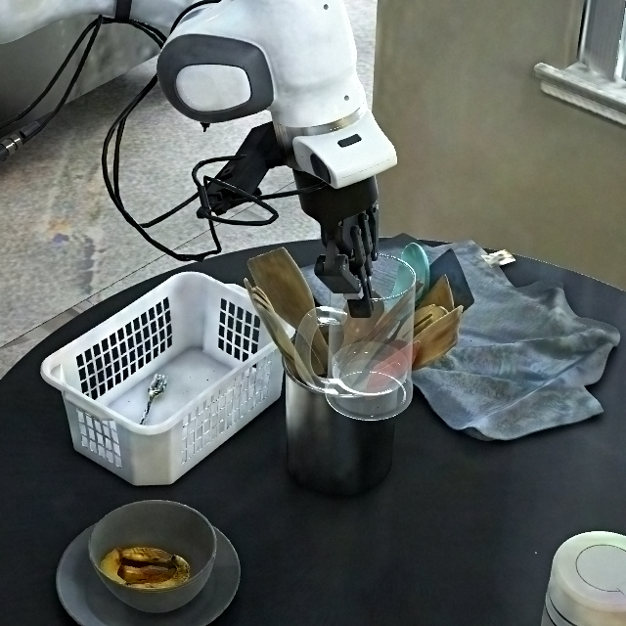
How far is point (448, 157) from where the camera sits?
108.93 inches

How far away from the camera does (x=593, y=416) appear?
202.0cm

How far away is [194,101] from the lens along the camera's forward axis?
1440mm

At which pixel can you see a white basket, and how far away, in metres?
(117, 442), 1.966 metres

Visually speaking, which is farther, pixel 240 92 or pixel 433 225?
pixel 433 225

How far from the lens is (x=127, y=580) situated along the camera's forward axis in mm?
1741

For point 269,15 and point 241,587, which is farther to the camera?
point 241,587

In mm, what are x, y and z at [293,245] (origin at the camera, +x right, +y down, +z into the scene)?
(-28, -98, 2323)

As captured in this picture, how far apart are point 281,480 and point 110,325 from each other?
0.287 m

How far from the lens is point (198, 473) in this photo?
1.926 m

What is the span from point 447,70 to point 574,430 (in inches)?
34.50

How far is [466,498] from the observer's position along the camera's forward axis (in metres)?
1.903

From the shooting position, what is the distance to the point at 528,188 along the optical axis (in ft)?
8.763

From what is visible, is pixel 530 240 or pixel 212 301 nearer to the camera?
pixel 212 301

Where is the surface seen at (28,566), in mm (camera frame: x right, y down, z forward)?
(-318, 284, 1797)

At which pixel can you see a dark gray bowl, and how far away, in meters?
(130, 530), 1.783 meters

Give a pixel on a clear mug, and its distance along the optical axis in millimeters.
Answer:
[360,354], 1619 millimeters

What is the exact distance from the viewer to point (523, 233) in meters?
2.724

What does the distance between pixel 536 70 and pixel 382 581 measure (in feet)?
3.395

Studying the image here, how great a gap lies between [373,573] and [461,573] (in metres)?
0.099
